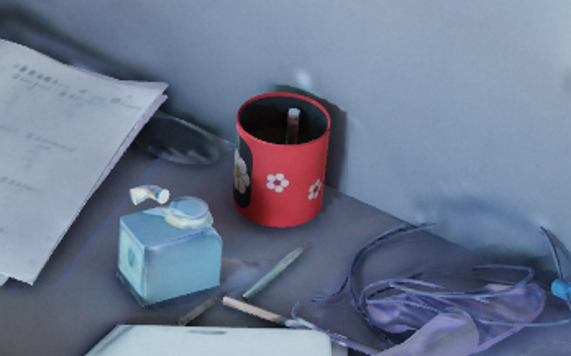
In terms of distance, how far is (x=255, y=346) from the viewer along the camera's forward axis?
118.68 inches

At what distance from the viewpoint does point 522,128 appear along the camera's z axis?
10.076 ft

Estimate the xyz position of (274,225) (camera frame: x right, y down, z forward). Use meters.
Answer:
(-0.010, 0.043, 3.176)

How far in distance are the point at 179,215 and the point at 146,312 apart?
89 millimetres

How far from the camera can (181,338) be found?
3.02 meters

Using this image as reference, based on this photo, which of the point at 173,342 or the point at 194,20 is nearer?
the point at 173,342

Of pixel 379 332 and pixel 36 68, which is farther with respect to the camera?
pixel 36 68

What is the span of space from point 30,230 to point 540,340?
0.46m

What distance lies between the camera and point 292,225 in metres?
3.18

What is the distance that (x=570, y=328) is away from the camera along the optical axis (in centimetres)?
308.8

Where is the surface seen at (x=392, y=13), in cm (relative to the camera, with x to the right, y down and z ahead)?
(9.4, -14.3, 309.7)

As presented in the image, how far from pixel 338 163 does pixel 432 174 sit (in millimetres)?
102

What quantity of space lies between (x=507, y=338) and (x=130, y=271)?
1.087ft

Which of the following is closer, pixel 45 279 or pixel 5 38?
pixel 45 279

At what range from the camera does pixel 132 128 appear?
3.25 meters

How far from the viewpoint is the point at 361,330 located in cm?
306.6

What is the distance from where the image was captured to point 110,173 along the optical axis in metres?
3.23
